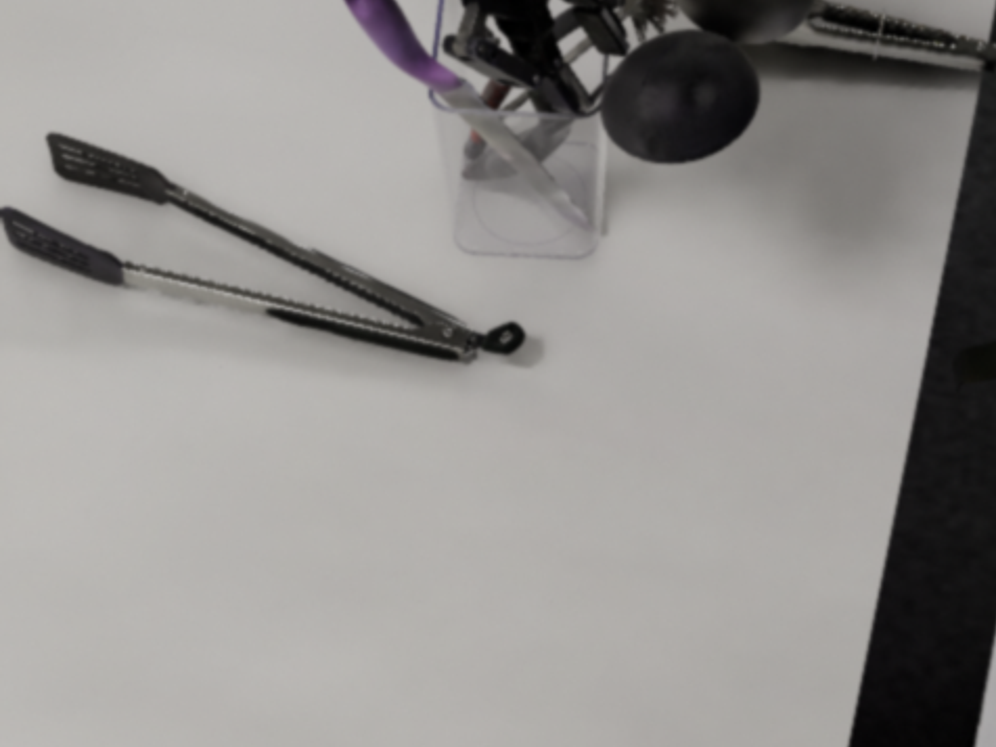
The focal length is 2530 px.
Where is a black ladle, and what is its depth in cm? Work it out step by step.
Pixel: (651, 99)
Edges: (626, 152), (735, 44)
Span in the image = sqrt((735 - 626)^2 + (152 - 44)^2) = 153 px
Actual span ≈ 8.7 cm
Distance from the camera = focal length * actual span / span in the image = 2530 * 8.7 / 153 = 143.9 cm
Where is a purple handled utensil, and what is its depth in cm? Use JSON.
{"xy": [396, 30], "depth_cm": 142.6}
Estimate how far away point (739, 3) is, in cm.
143.2
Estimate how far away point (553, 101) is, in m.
1.461
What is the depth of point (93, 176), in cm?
166.1
